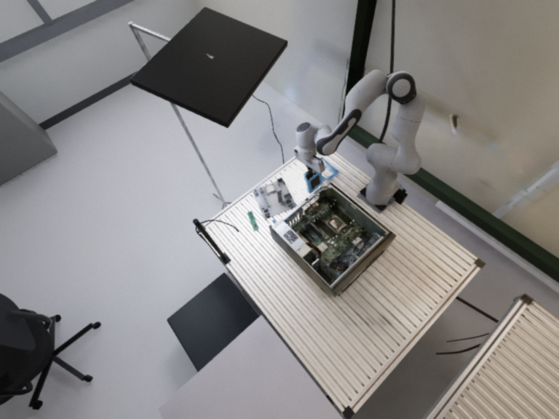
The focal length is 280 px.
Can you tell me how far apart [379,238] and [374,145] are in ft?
1.469

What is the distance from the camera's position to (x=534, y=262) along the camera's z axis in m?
1.966

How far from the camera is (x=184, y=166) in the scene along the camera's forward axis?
116.99 inches

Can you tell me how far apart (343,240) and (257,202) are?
56.0 cm

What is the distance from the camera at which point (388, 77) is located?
46.46 inches

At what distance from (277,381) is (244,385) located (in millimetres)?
152

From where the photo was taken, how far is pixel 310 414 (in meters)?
1.182

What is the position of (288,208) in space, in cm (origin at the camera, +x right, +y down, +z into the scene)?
(5.4, -0.7, 166.3)

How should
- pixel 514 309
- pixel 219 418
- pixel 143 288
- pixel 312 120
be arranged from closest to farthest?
pixel 219 418, pixel 514 309, pixel 143 288, pixel 312 120

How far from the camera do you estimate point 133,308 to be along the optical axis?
2289mm

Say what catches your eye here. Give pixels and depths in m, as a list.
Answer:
- grey parts holder (282, 198): 1.657 m

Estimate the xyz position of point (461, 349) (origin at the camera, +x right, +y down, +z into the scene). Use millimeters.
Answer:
(1263, 974, 1943)

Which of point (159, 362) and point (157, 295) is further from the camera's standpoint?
point (157, 295)

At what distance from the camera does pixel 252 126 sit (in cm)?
316.6

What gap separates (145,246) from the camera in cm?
255.3

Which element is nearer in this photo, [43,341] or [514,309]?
[514,309]

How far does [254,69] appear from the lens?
1.104 metres

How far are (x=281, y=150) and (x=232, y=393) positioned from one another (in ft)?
7.404
